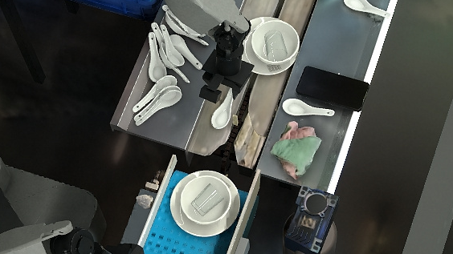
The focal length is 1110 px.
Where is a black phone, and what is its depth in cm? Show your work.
Location: (334, 90)
Edge pixels: (299, 79), (366, 98)
Apparent size = √((366 − 299)² + (98 − 79)²) = 70 px
True size ≈ 16.4 cm
Depth = focal length × true size / apparent size = 1110 × 16.4 / 70 = 260.1 cm
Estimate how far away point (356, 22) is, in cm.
271.2
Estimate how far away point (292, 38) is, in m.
2.692
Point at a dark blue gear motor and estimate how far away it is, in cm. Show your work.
Location: (311, 211)
Edge pixels: (286, 219), (333, 222)
Apparent size = √((333 − 286)² + (222 − 219)²) = 47 px
True size ≈ 10.8 cm
Depth = focal length × true size / apparent size = 1110 × 10.8 / 47 = 255.1 cm
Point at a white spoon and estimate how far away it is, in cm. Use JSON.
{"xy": [299, 108], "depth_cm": 261.5}
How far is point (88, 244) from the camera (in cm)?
208.9
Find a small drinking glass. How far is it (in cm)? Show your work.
Location: (210, 193)
Edge pixels: (197, 210), (217, 190)
Apparent size = √((217 − 197)² + (210 − 190)²) = 28 px
True size ≈ 6.2 cm
Depth = focal length × true size / apparent size = 1110 × 6.2 / 28 = 245.8 cm
